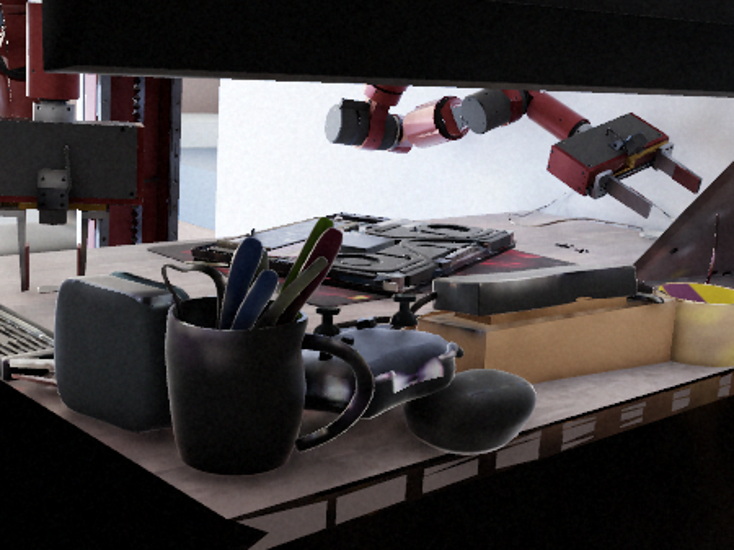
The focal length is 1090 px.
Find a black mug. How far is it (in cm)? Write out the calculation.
Position in the image: (217, 403)
Opposite edges: (166, 370), (366, 362)
Apparent size = √((366 − 166)² + (370 − 362)²) = 200 px
Actual size ≈ 11.3 cm
Distance from the camera = focal length × actual size / apparent size = 1090 × 11.3 / 200 = 61.6 cm
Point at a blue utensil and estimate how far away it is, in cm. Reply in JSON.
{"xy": [260, 299], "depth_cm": 58.6}
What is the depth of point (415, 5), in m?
0.778
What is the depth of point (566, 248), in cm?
142.8
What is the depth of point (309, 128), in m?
2.143
